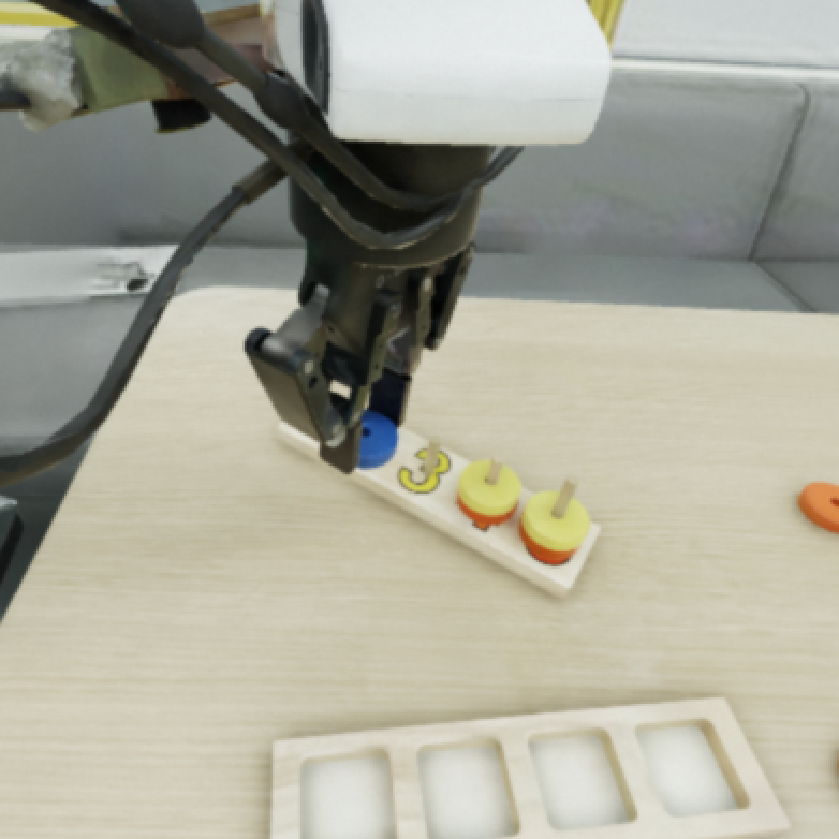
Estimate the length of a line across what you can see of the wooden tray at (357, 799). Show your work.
Physical size ≈ 21.4 cm
Edges: (270, 819), (755, 759)
Size in pixels = sqrt((755 - 270)^2 + (819 - 759)^2) = 489 px
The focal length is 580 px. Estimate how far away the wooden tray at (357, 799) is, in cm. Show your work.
Depth = focal length * physical size / size in pixels = 580 * 21.4 / 489 = 25.4 cm
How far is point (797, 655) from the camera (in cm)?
31.3
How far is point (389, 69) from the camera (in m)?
0.120
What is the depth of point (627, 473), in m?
0.404
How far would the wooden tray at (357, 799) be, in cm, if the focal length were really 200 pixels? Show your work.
Depth = focal length * physical size / size in pixels = 200 * 21.4 / 489 = 8.8 cm
